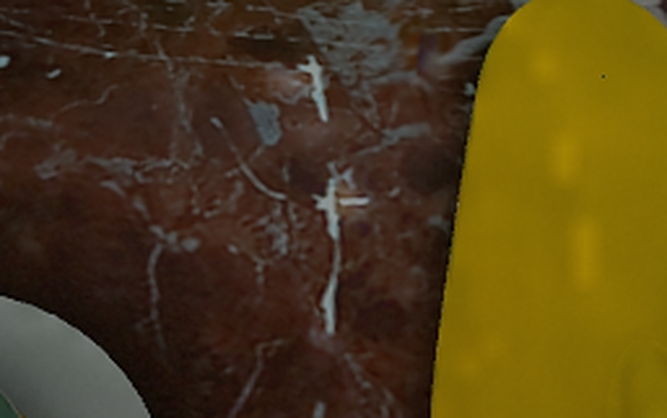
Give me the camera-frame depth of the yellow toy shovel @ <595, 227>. 217 mm
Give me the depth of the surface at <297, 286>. 220 mm
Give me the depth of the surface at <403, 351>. 217 mm
